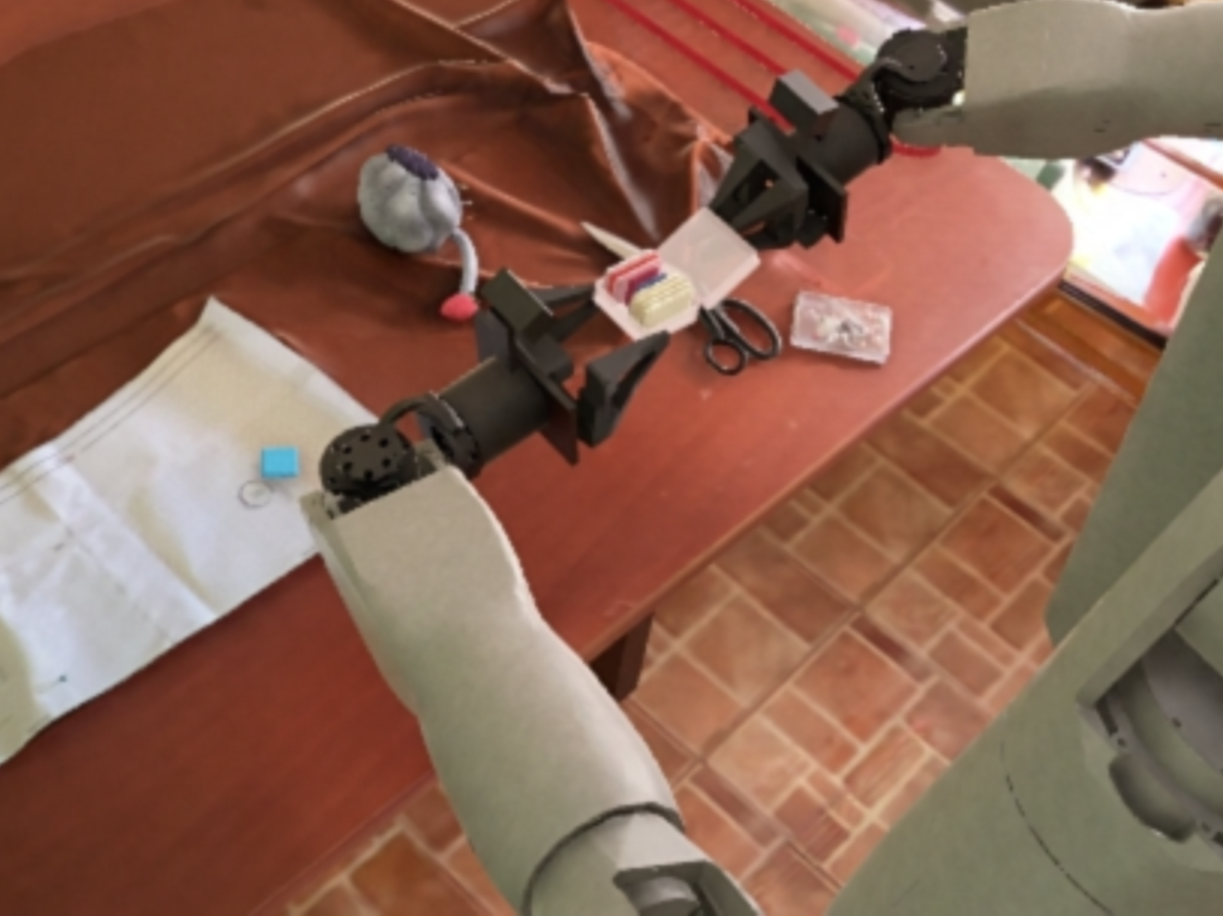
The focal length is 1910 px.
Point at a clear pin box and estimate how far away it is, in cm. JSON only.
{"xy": [824, 331], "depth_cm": 154.9}
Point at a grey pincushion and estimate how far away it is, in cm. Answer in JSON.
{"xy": [398, 190], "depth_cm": 153.2}
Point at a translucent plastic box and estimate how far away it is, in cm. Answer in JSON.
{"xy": [689, 253], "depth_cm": 132.8}
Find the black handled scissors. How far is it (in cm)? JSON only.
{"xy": [713, 325], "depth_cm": 154.7}
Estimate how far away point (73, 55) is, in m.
1.716
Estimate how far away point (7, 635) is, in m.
1.267
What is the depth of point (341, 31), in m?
1.782
